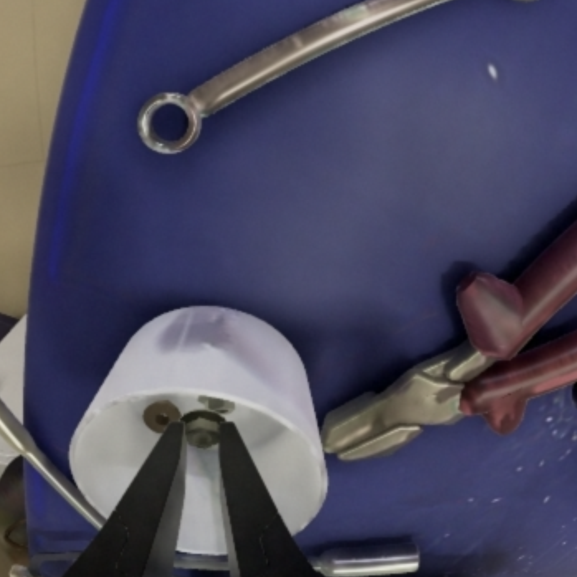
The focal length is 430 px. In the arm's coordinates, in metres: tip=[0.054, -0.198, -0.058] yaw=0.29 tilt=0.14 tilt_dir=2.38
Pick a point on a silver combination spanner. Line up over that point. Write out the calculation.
Silver combination spanner: at (321, 40)
Spot straight below the gripper: (205, 395)
Gap right in the picture ~ 0.030 m
Gap up in the picture ~ 0.103 m
Picture right, in the arm's axes = (cos(yaw), sin(yaw)) = (cos(0.29), sin(0.29)) = (0.958, 0.286)
Picture up, in the arm's axes = (-sin(yaw), cos(yaw)) = (-0.286, 0.958)
Move = gap right * picture right + gap up * picture up = 0.030 * (0.958, 0.286) + 0.103 * (-0.286, 0.958) = (-0.001, 0.107) m
Target = tip + move = (0.054, -0.198) + (-0.001, 0.107) = (0.053, -0.091) m
Length of the move = sqrt((-0.001)**2 + 0.107**2) = 0.107 m
Lined up already (within 0.02 m)? 0.107 >= 0.02, so no
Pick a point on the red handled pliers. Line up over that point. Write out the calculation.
Red handled pliers: at (519, 309)
Spot straight below the gripper: (205, 395)
Gap right in the picture ~ 0.094 m
Gap up in the picture ~ 0.038 m
Picture right, in the arm's axes = (cos(yaw), sin(yaw)) = (cos(0.29), sin(0.29)) = (0.958, 0.286)
Picture up, in the arm's axes = (-sin(yaw), cos(yaw)) = (-0.286, 0.958)
Move = gap right * picture right + gap up * picture up = 0.094 * (0.958, 0.286) + 0.038 * (-0.286, 0.958) = (0.079, 0.063) m
Target = tip + move = (0.054, -0.198) + (0.079, 0.063) = (0.133, -0.135) m
Length of the move = sqrt(0.079**2 + 0.063**2) = 0.101 m
Lined up already (within 0.02 m)? 0.101 >= 0.02, so no
